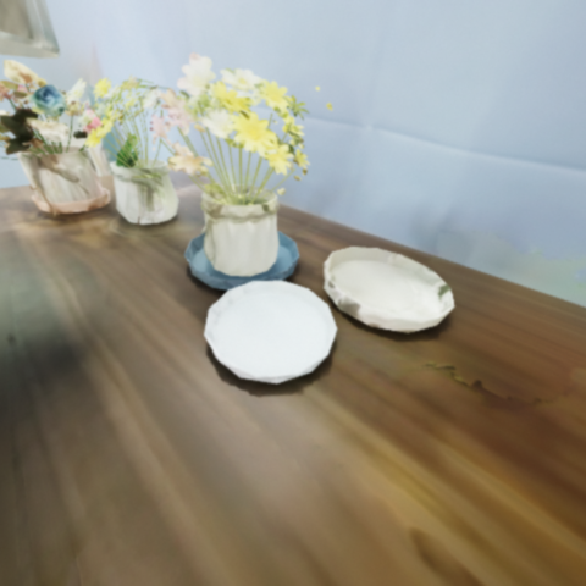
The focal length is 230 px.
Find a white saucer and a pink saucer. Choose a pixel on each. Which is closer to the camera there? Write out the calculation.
White saucer: at (250, 336), depth ≈ 19.8 cm
Pink saucer: at (101, 199), depth ≈ 41.2 cm
Compare the depths: 19.8 < 41.2
Closer: white saucer
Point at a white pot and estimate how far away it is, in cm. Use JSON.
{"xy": [70, 176], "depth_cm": 37.0}
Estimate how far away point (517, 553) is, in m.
0.11
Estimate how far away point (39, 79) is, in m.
0.34
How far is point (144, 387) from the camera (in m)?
0.16
